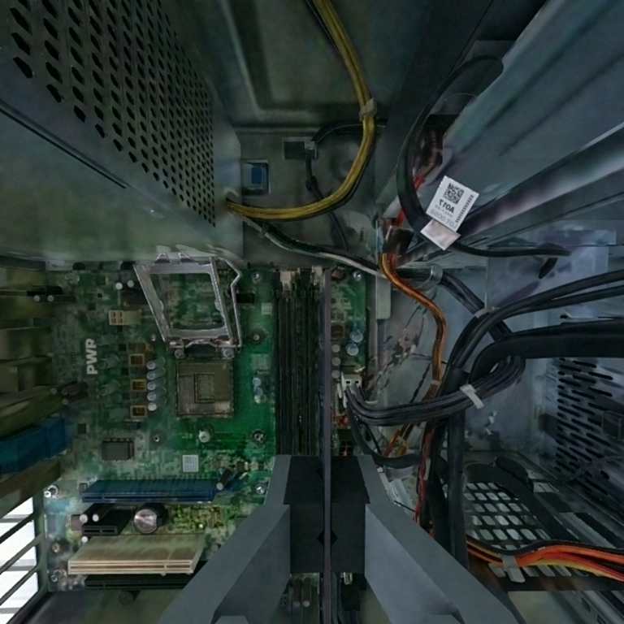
Q1. Lateral offset, tool tip to the black wire @ (483,470)?
A. right: 9.7 cm
B. left: 9.7 cm
A1. A

Q2. depth from camera for the black wire @ (483,470)
A. 11.1 cm
B. 20.6 cm
C. 5.9 cm
A2. A

